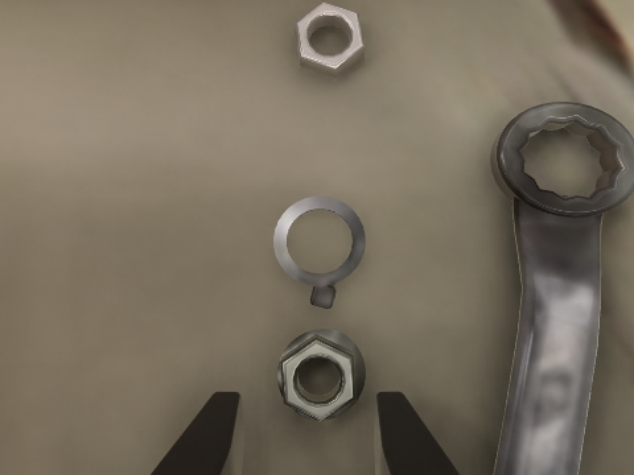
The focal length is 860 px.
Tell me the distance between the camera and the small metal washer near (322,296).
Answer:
It's roughly 14.6 centimeters from the lens.
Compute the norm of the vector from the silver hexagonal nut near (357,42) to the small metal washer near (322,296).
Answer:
roughly 4.4 centimeters
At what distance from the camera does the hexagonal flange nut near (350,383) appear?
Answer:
14.1 centimeters, roughly.
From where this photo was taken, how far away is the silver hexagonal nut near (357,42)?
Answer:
Somewhere near 14.9 centimeters.
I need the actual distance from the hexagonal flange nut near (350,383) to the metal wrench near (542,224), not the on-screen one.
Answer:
Estimated: 4.1 centimeters.
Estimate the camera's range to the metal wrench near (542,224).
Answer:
The camera is 14.0 centimeters from the metal wrench near (542,224).
